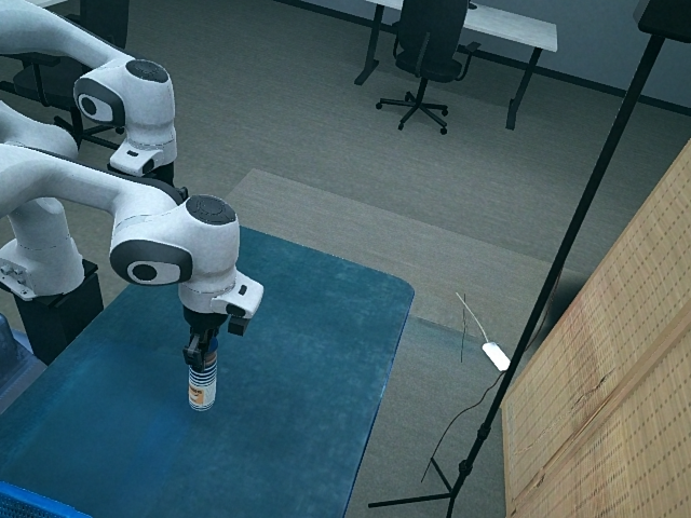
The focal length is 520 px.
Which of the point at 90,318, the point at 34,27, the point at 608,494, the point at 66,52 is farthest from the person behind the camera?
the point at 90,318

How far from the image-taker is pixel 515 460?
1.951 meters

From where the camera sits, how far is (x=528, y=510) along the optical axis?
170.1 centimetres

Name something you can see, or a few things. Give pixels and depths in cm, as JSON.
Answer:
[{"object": "white power strip", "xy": [501, 363], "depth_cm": 243.1}]

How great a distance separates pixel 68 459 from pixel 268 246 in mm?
772

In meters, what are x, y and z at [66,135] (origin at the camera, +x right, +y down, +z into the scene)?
(-0.623, -0.276, 1.162)

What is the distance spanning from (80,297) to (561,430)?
4.820 ft

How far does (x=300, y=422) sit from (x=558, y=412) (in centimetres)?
97.9

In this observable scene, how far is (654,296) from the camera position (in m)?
1.356

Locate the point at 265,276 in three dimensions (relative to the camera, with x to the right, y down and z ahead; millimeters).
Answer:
(-228, 51, 1475)

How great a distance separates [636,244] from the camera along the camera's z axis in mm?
1497

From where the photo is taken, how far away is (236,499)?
100.3cm

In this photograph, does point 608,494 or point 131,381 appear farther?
point 608,494

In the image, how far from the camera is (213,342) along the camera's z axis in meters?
0.934

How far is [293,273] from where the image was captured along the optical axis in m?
1.505

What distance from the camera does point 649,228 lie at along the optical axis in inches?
57.14

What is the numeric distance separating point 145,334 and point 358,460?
0.588m

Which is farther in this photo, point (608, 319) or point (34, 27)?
point (608, 319)
